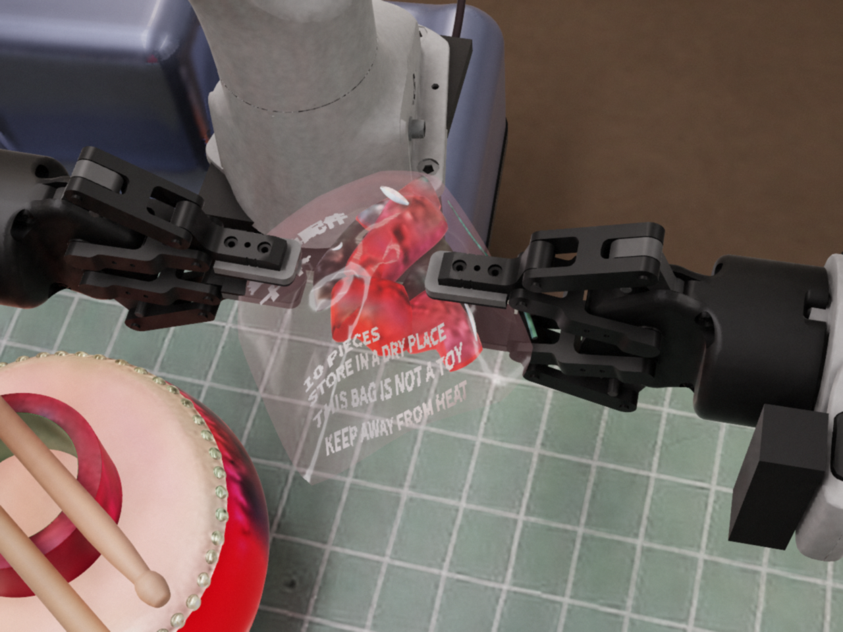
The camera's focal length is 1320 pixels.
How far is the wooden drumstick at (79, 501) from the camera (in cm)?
66.0
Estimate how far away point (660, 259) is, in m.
0.541
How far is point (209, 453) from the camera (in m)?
0.769
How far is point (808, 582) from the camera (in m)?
0.829
